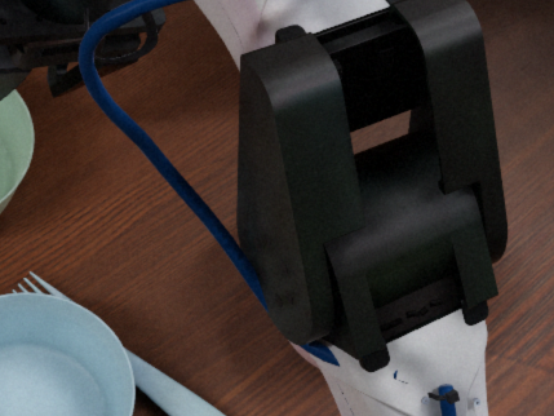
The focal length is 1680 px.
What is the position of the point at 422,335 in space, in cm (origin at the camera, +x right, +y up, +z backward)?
(5.8, -5.0, -66.5)

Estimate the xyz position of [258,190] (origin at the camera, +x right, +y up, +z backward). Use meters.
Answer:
(-0.007, 0.007, -0.641)

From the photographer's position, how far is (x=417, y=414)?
672 mm

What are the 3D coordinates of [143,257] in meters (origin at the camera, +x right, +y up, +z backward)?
(-0.080, -0.030, -1.023)

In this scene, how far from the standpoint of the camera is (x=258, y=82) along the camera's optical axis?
601 mm

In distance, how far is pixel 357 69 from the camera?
0.636 meters

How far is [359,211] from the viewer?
2.064ft

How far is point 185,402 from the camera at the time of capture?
970 mm

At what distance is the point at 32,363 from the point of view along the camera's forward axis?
97.6cm

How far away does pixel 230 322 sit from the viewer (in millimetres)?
1010

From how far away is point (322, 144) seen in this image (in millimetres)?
612

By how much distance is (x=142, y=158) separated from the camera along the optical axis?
1.058 meters
